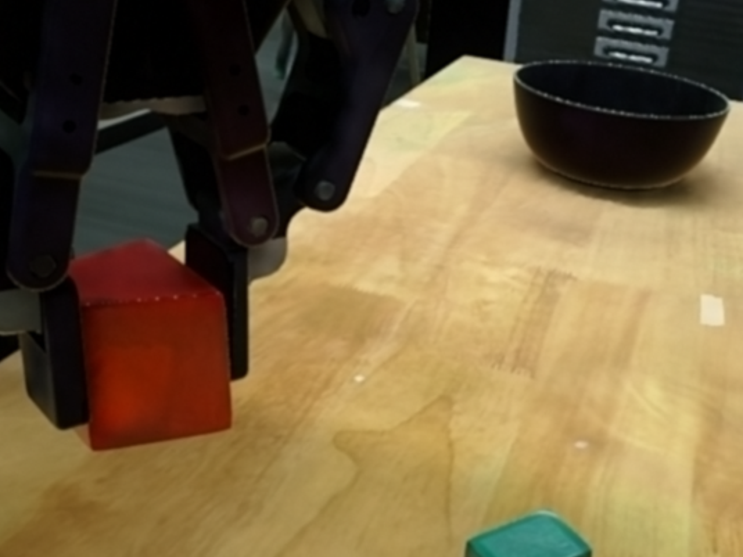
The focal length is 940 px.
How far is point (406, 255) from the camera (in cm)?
56.5
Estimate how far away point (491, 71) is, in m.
1.05
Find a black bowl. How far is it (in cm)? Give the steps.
Location: (596, 140)
Edges: (515, 111), (713, 144)
Apparent size = sqrt((713 - 515)^2 + (144 - 111)^2) = 201 px
True size ≈ 15.1 cm
Distance from the camera = focal length * true size / apparent size = 940 * 15.1 / 201 = 70.6 cm
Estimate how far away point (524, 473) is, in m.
0.38
